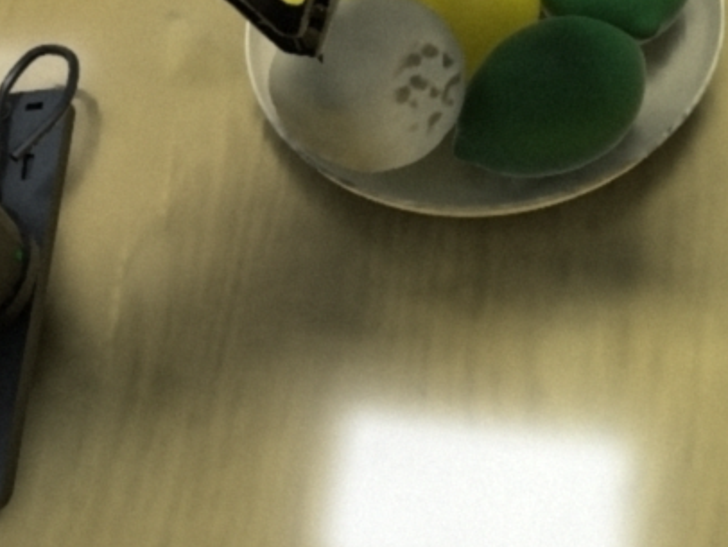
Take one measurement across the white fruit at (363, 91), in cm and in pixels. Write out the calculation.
Actual size ≈ 6.9 cm
Edge pixels: (299, 142), (448, 26)
Size in the image = √((448 - 299)² + (142 - 26)²) = 189 px
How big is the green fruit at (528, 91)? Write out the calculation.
Actual size ≈ 6.1 cm
Edge pixels: (470, 77), (636, 118)
Size in the image = √((636 - 470)² + (118 - 77)²) = 171 px
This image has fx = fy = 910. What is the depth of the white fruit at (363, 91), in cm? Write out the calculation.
Distance = focal length · actual size / size in the image = 910 · 6.9 / 189 = 33.2 cm
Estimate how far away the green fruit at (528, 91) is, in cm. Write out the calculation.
Distance = focal length · actual size / size in the image = 910 · 6.1 / 171 = 32.5 cm
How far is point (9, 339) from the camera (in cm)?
38.3
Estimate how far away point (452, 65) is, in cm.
33.8
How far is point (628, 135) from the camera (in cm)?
36.1
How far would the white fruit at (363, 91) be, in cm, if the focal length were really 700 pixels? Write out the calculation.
Distance = focal length · actual size / size in the image = 700 · 6.9 / 189 = 25.6 cm
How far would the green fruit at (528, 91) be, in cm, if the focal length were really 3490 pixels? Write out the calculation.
Distance = focal length · actual size / size in the image = 3490 · 6.1 / 171 = 124.5 cm
